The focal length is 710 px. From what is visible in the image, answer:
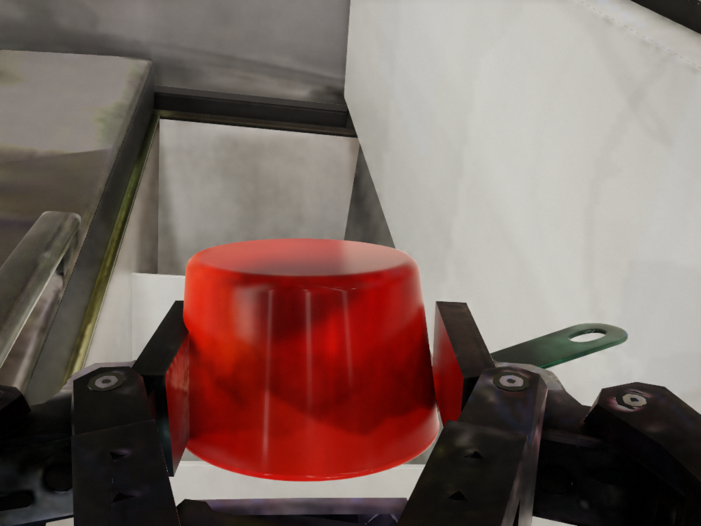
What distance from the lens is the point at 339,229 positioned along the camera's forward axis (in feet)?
4.581

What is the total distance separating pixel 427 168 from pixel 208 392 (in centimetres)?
54.5

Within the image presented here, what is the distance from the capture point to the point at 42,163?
2.716ft

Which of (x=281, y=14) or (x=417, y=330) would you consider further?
(x=281, y=14)

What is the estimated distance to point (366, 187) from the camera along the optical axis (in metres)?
1.217

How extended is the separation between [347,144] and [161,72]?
0.368 m

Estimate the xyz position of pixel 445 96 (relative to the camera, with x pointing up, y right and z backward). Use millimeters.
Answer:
(140, 80, -604)

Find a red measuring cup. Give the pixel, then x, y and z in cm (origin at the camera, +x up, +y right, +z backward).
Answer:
(335,333), at (-1.3, -0.3, -13.4)

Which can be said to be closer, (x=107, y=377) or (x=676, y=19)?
(x=107, y=377)

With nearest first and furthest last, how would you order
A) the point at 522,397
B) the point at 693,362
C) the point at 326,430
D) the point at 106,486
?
the point at 106,486 → the point at 522,397 → the point at 326,430 → the point at 693,362

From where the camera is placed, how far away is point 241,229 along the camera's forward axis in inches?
53.93

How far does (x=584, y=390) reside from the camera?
0.354 meters

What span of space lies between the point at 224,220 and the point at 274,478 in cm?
124.7

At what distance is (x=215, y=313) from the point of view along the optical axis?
0.454 ft

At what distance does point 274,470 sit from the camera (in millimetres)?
135

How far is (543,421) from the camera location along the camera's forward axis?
117 millimetres

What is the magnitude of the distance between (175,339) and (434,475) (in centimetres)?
7.1

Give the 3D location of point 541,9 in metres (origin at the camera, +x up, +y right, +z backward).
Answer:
(0.144, 0.108, -0.405)
